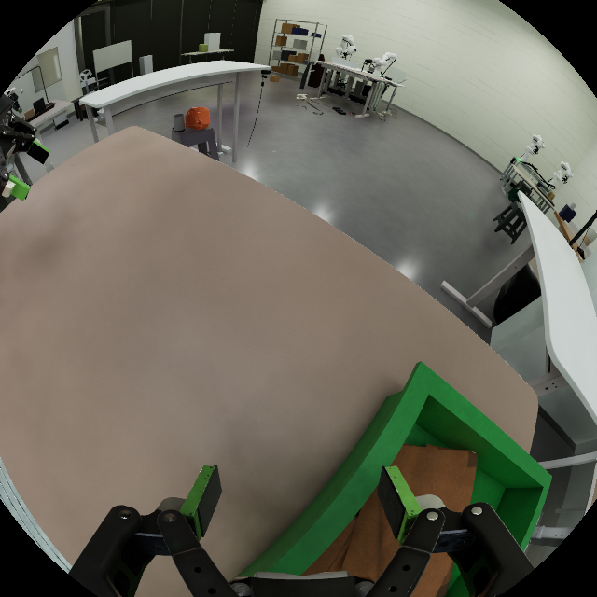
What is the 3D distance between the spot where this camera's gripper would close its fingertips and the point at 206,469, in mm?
51

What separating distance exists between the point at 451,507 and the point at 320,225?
41.3 cm

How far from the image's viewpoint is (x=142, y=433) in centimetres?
18.5

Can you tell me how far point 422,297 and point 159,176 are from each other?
49.7cm

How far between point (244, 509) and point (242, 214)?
374 mm

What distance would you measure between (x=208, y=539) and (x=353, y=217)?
6.219 feet

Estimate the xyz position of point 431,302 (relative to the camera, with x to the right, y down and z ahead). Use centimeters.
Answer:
(19.7, 0.6, 33.1)

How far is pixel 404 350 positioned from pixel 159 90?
1.552 metres

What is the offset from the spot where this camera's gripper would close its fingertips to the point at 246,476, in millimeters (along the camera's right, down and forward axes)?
(-49, 69, 72)

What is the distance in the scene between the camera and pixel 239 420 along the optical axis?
0.214 m

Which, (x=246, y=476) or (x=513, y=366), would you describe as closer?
(x=246, y=476)

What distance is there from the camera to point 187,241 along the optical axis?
1.015ft

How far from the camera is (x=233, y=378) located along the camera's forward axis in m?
0.234

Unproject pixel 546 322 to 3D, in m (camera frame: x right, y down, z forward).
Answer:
(0.625, 0.060, 0.399)

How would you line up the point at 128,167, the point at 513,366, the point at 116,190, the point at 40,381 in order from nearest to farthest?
the point at 40,381 → the point at 116,190 → the point at 128,167 → the point at 513,366

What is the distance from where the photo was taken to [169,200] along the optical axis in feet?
1.133

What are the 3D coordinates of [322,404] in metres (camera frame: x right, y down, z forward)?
(0.024, 0.108, 0.236)

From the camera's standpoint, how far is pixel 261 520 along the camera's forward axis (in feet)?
0.543

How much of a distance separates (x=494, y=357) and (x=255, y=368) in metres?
0.366

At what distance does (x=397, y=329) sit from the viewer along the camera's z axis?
29.7 cm

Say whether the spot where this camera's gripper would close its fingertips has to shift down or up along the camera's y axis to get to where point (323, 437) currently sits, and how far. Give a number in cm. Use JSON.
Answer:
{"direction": "down", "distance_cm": 4.1}

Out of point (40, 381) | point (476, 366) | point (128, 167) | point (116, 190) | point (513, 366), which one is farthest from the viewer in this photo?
point (513, 366)

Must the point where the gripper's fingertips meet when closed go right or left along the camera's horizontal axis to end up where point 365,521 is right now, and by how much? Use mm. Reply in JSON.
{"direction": "right", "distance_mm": 63}

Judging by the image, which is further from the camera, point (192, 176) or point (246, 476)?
point (192, 176)

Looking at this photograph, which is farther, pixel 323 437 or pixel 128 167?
pixel 128 167

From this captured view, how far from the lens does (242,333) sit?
10.24 inches

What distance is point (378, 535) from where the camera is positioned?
0.150 meters
